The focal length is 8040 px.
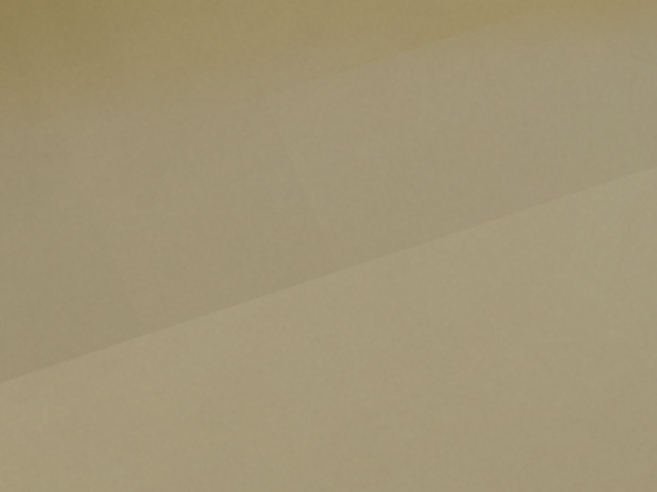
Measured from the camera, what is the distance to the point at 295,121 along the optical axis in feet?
3.060

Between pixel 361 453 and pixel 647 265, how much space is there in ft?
0.136

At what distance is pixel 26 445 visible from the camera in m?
0.912

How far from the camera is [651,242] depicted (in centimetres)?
92.8

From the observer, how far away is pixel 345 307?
922mm

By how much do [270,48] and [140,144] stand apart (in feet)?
0.065

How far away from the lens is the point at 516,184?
93.1 centimetres

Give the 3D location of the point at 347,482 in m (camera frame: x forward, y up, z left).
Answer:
(0.912, -0.027, -0.002)

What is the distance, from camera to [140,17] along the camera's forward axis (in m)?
0.937

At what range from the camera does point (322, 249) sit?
92.5 centimetres

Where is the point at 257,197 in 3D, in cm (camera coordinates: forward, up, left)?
(92.8, 0.6, 0.8)

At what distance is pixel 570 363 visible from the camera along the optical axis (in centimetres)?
92.1

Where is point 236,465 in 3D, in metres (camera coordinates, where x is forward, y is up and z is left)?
(0.912, -0.025, 0.010)

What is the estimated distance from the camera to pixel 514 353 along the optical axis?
0.921m
